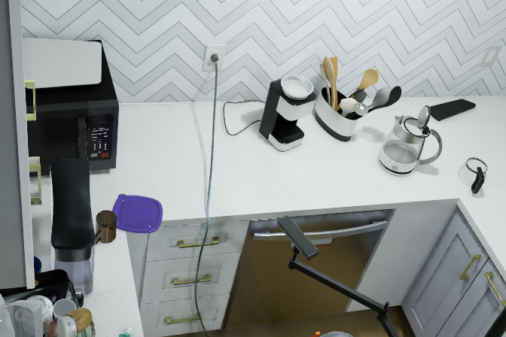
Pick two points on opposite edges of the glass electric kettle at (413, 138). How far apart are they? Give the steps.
True size ~ 24.6 cm
Edge pixels: (378, 152), (435, 131)
Apparent size = sqrt((435 - 378)**2 + (152 - 131)**2) = 61 px
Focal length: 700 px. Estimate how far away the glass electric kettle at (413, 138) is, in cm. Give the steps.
Distance from the camera = focal length * true size / apparent size = 700 * 24.6 / 61 = 282.3 cm
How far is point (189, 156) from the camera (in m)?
2.70
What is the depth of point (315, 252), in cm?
202.9
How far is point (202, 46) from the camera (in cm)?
274.1
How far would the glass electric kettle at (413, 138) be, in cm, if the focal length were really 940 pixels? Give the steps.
Distance from the camera = focal length * true size / apparent size = 940 * 24.6 / 61 = 379.1 cm
